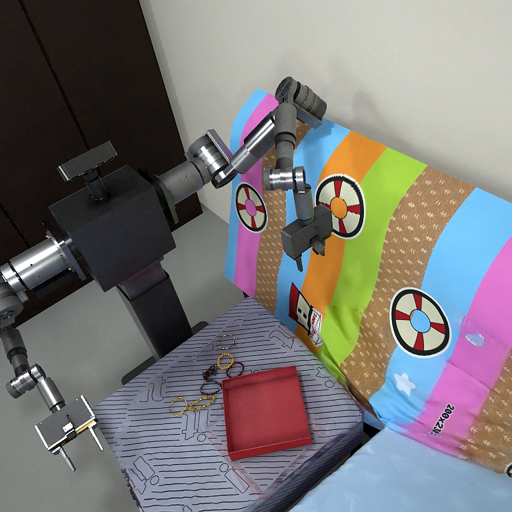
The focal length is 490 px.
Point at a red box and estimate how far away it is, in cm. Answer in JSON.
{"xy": [261, 428], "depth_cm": 150.1}
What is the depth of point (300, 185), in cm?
122.2
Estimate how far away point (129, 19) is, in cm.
217.6
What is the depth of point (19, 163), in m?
2.187
